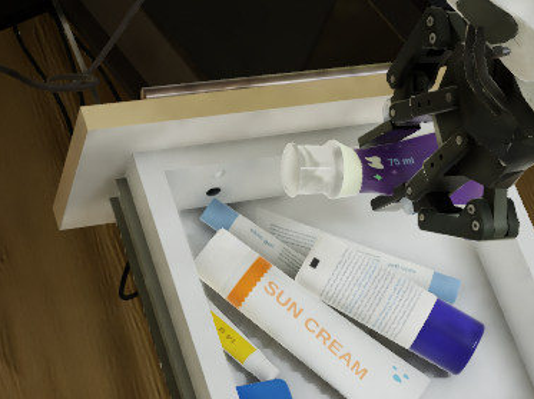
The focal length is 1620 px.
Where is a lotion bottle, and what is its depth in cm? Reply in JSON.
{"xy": [391, 293], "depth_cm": 99.7}
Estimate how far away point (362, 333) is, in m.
1.005
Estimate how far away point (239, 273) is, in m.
0.979
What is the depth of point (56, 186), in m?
1.838
